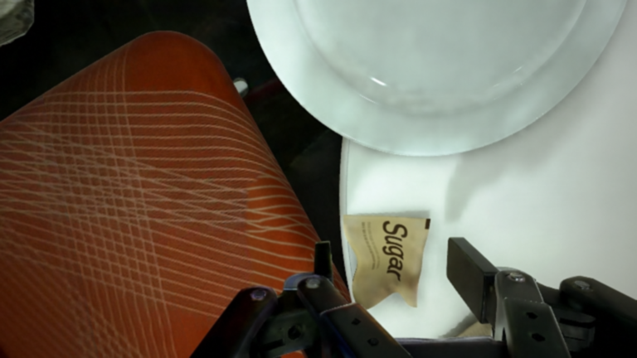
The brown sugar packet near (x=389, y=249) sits 0.184 metres from the camera.
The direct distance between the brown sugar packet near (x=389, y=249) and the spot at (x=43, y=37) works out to 1.098 metres.
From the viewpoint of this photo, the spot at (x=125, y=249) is 0.473 metres away.
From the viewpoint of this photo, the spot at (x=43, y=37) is 0.869 metres away.
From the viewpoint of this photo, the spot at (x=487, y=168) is 0.181 metres away.
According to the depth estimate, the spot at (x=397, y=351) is 0.078 metres from the camera.
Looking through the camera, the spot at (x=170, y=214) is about 0.461 metres away.
